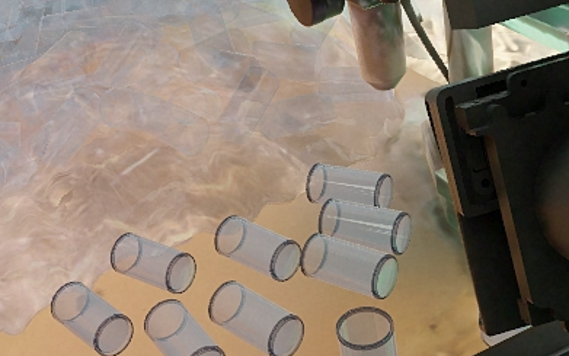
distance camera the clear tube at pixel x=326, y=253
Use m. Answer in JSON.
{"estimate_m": 0.555}
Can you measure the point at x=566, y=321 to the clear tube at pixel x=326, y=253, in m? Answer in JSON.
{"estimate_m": 0.235}
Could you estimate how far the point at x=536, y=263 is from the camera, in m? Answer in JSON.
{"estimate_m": 0.322}
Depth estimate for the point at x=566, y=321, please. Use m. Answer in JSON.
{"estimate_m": 0.333}
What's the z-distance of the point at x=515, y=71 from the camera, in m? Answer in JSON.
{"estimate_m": 0.319}
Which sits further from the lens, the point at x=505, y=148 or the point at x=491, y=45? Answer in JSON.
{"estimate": "point at x=491, y=45"}
